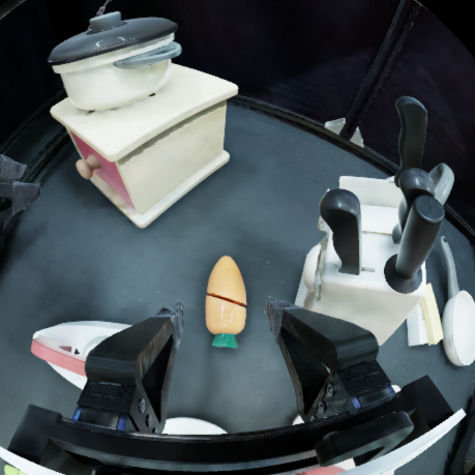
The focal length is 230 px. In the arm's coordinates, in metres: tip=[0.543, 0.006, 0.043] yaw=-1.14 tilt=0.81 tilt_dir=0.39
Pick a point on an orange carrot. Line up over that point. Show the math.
Orange carrot: at (226, 310)
Spot straight below the gripper: (219, 312)
Offset right in the picture ≈ 0.005 m
Offset up in the picture ≈ 0.001 m
Picture right, in the arm's axes = (cos(yaw), sin(yaw)) = (cos(-1.14), sin(-1.14)) = (0.418, -0.909)
Picture up, in the arm's axes = (-sin(yaw), cos(yaw)) = (0.909, 0.418)
Move = offset right · picture right + offset up · picture up = 0.005 · (0.418, -0.909) + 0.001 · (0.909, 0.418) = (0.003, -0.004) m
New position = tip + move = (0.543, 0.006) + (0.003, -0.004) = (0.546, 0.002) m
Distance to move = √(0.003² + (-0.004)²) = 0.005 m
Lined up to begin with (within 0.02 m)? 0.005 < 0.02, so yes
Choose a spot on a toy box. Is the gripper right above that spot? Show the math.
Toy box: at (150, 147)
Spot straight below the gripper: (219, 312)
Offset right in the picture ≈ -0.056 m
Offset up in the picture ≈ 0.129 m
Picture right, in the arm's axes = (cos(yaw), sin(yaw)) = (cos(-1.14), sin(-1.14)) = (0.418, -0.909)
Picture up, in the arm's axes = (-sin(yaw), cos(yaw)) = (0.909, 0.418)
Move = offset right · picture right + offset up · picture up = -0.056 · (0.418, -0.909) + 0.129 · (0.909, 0.418) = (0.094, 0.105) m
New position = tip + move = (0.543, 0.006) + (0.094, 0.105) = (0.637, 0.111) m
Distance to move = √(0.094² + 0.105²) = 0.141 m
Lined up (within 0.02 m)? 0.141 ≥ 0.02, so no
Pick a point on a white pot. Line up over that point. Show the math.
White pot: at (142, 64)
Spot straight below the gripper: (219, 312)
Offset right in the picture ≈ -0.057 m
Offset up in the picture ≈ 0.152 m
Picture right, in the arm's axes = (cos(yaw), sin(yaw)) = (cos(-1.14), sin(-1.14)) = (0.418, -0.909)
Picture up, in the arm's axes = (-sin(yaw), cos(yaw)) = (0.909, 0.418)
Move = offset right · picture right + offset up · picture up = -0.057 · (0.418, -0.909) + 0.152 · (0.909, 0.418) = (0.114, 0.115) m
New position = tip + move = (0.543, 0.006) + (0.114, 0.115) = (0.657, 0.121) m
Distance to move = √(0.114² + 0.115²) = 0.162 m
Lined up to begin with (within 0.02 m)? 0.162 ≥ 0.02, so no
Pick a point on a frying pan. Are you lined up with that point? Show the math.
Frying pan: at (458, 303)
Spot straight below the gripper: (219, 312)
Offset right in the picture ≈ 0.404 m
Offset up in the picture ≈ -0.028 m, ignoring height (the point only appears above the landing spot because of the viewpoint)
Picture right, in the arm's axes = (cos(yaw), sin(yaw)) = (cos(-1.14), sin(-1.14)) = (0.418, -0.909)
Picture up, in the arm's axes = (-sin(yaw), cos(yaw)) = (0.909, 0.418)
Move = offset right · picture right + offset up · picture up = 0.404 · (0.418, -0.909) + (-0.028) · (0.909, 0.418) = (0.143, -0.379) m
New position = tip + move = (0.543, 0.006) + (0.143, -0.379) = (0.686, -0.373) m
Distance to move = √(0.143² + (-0.379)²) = 0.405 m
Lined up (within 0.02 m)? 0.405 ≥ 0.02, so no
